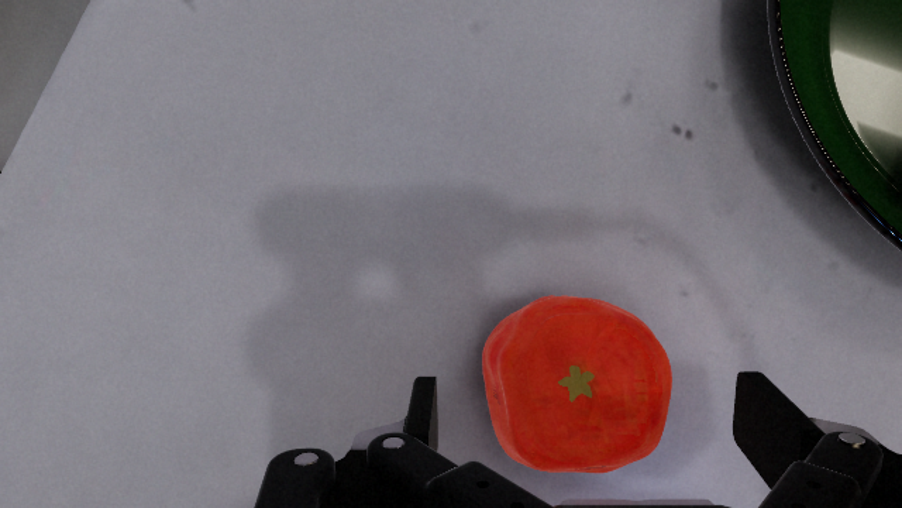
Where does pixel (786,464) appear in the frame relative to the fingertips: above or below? below
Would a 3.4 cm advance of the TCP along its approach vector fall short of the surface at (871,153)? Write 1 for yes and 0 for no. 1
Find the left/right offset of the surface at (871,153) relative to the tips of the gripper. 12.2 cm to the right
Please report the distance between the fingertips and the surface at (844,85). 16.8 cm
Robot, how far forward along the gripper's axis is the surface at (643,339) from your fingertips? 0.5 cm
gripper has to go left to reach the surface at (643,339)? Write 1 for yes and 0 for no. 0
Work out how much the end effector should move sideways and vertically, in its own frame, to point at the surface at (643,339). 2.0 cm to the right, 1.4 cm up
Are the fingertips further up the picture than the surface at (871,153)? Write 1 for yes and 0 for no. 0
